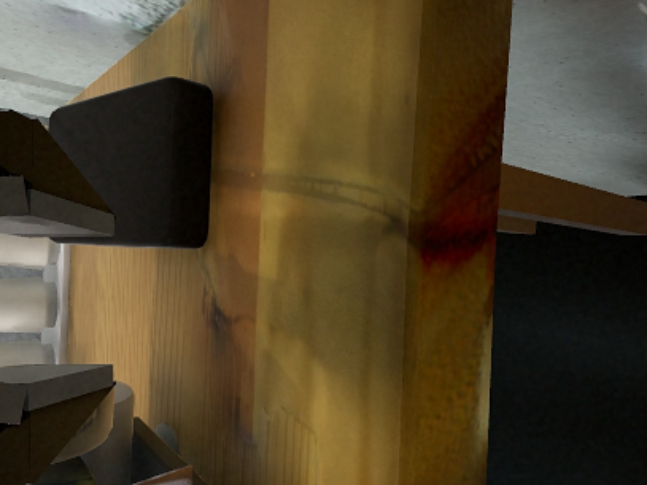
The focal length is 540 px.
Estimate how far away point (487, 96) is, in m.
0.174
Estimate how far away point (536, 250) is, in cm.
102.0
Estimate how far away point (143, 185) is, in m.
0.264
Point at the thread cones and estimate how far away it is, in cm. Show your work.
Pixel: (30, 296)
Edge pixels: (6, 278), (6, 332)
Apparent span = 332 - 278 = 54 px
Physical span ≈ 4.7 cm
Depth = focal length · physical span / apparent span = 540 · 4.7 / 54 = 47.0 cm
